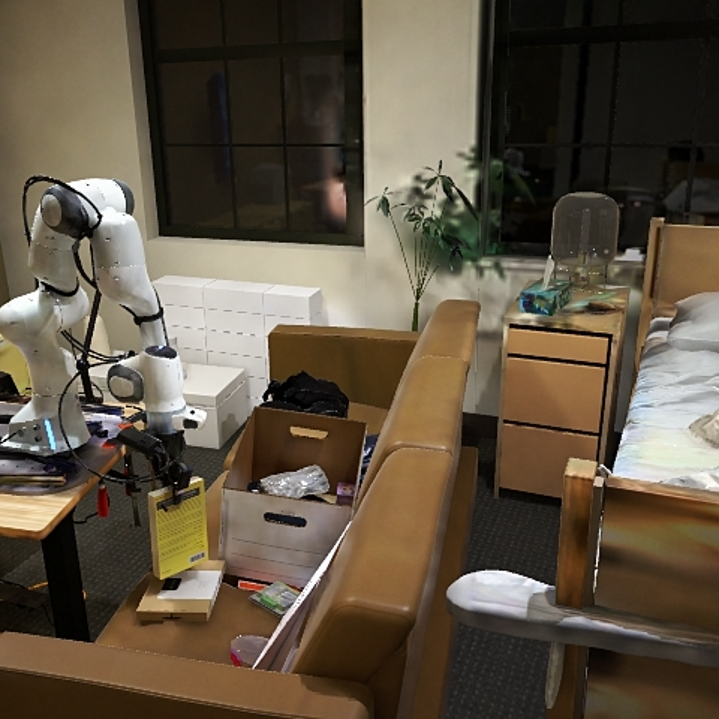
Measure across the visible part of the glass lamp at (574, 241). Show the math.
Physical size ~ 23.1 cm
Endpoints: (551, 240), (616, 245)
Size in pixels = sqrt((616 - 551)**2 + (245 - 240)**2) = 65 px
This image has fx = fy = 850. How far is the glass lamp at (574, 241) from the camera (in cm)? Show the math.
Distance = focal length * physical size / size in pixels = 850 * 23.1 / 65 = 302.1 cm
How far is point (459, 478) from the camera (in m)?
2.86
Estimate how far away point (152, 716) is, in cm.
141.3
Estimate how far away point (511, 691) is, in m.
2.33
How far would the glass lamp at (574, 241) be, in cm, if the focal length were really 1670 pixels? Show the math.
Distance = focal length * physical size / size in pixels = 1670 * 23.1 / 65 = 593.5 cm
